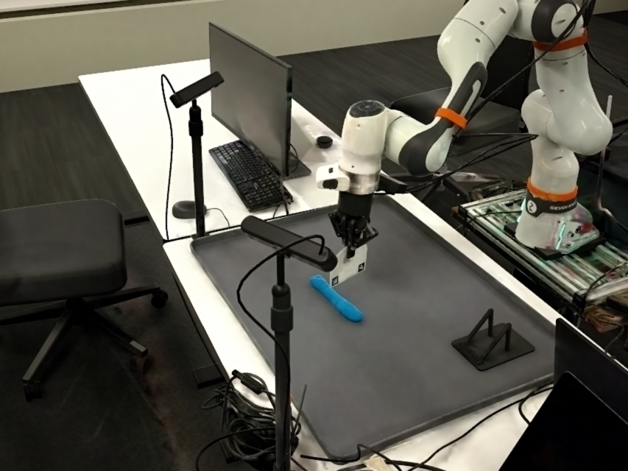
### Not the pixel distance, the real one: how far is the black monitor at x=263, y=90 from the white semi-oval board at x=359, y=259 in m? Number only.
0.66

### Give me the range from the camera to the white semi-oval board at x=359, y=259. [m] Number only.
1.58

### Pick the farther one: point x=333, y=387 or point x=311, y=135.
point x=311, y=135

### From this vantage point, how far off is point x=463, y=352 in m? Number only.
1.45

